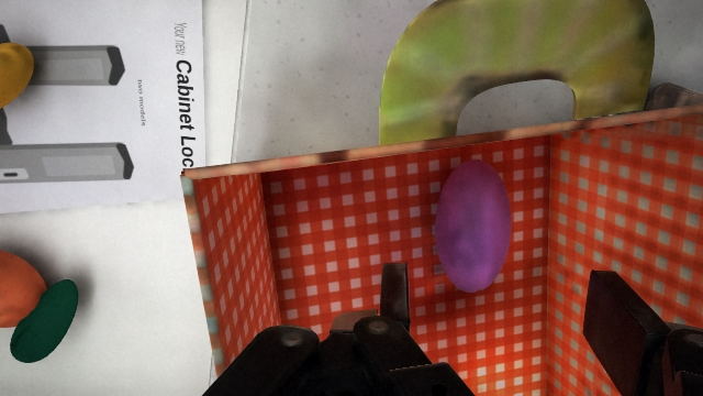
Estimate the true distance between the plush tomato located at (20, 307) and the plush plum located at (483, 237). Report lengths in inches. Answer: Approximately 12.5 inches
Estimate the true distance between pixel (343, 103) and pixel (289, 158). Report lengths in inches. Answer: Approximately 4.3 inches
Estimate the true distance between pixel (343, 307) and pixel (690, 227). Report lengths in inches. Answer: Approximately 6.0 inches
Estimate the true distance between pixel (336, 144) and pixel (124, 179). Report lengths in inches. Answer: Approximately 8.3 inches
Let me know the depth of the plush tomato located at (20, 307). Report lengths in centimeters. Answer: Approximately 36.9 centimeters
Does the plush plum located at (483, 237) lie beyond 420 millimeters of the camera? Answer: No
